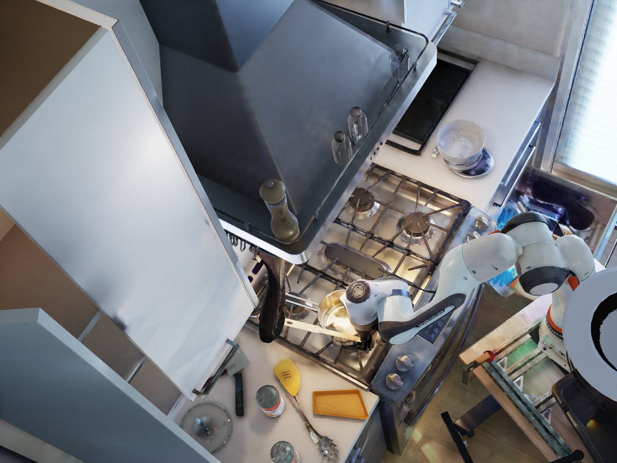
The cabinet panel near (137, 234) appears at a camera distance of 4.5 ft.
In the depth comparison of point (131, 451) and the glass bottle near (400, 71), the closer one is point (131, 451).
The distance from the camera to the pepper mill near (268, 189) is 5.2 ft.
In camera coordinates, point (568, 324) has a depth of 2.4 ft.
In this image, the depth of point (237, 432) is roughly 7.7 ft.
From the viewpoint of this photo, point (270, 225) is 5.6 ft away.
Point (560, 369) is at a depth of 7.5 ft.
